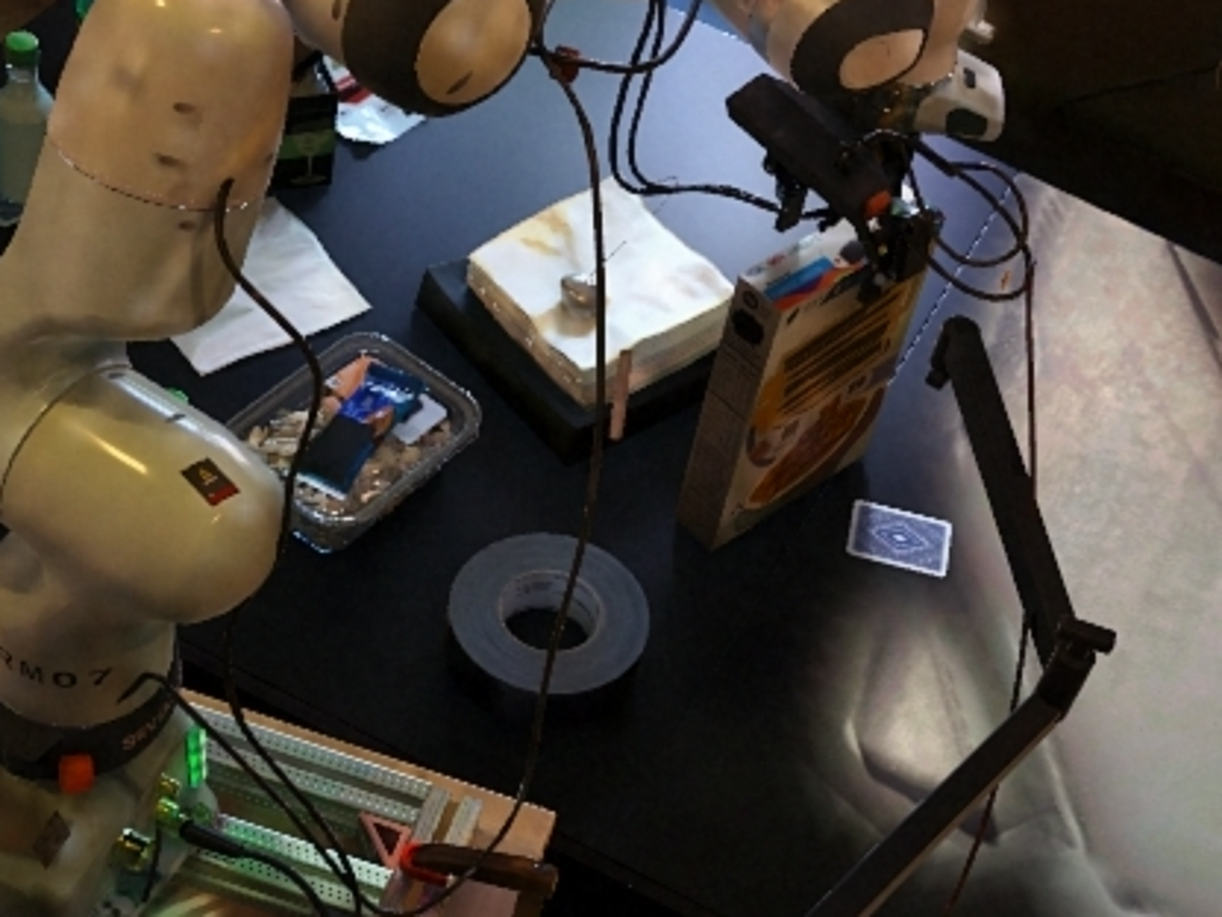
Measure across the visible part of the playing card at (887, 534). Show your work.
Actual size: about 8.7 cm
Edges: (852, 526), (948, 550)
Apparent size = sqrt((948 - 852)^2 + (550 - 526)^2) = 99 px
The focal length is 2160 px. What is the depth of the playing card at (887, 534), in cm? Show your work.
Depth = focal length * actual size / apparent size = 2160 * 8.7 / 99 = 189.8 cm
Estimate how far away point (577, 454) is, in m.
1.83
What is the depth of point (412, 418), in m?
1.74
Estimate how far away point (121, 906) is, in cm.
137.1
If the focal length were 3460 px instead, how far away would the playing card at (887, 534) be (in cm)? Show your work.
Depth = focal length * actual size / apparent size = 3460 * 8.7 / 99 = 304.1 cm
